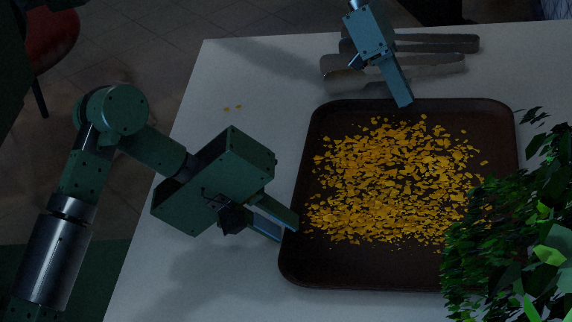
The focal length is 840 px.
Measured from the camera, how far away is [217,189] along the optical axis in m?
1.00

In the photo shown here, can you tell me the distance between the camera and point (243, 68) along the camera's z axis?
146.9 cm

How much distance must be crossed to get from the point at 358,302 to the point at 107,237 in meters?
1.43

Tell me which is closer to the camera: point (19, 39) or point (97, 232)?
point (19, 39)

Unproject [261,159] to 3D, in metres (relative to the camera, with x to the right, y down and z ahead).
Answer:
(-0.029, -0.002, 0.989)

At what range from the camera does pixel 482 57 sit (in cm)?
140.7

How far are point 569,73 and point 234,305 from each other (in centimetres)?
68.5

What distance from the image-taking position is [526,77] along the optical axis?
4.410 feet

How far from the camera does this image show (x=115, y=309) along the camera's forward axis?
3.382ft

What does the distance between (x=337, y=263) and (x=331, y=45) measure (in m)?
0.56

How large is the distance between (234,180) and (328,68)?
0.47 meters

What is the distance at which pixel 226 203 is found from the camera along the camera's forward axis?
1.01 meters

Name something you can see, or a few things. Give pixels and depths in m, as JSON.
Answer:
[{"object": "brown tray", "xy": [337, 118], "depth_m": 1.300}]

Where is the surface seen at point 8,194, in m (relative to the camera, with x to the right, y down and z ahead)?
(-0.832, 0.099, 2.512)

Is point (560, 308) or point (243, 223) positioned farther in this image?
point (243, 223)

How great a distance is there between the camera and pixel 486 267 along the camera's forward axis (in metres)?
0.53

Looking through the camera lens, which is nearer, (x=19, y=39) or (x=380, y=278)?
(x=380, y=278)

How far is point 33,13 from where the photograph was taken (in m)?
2.38
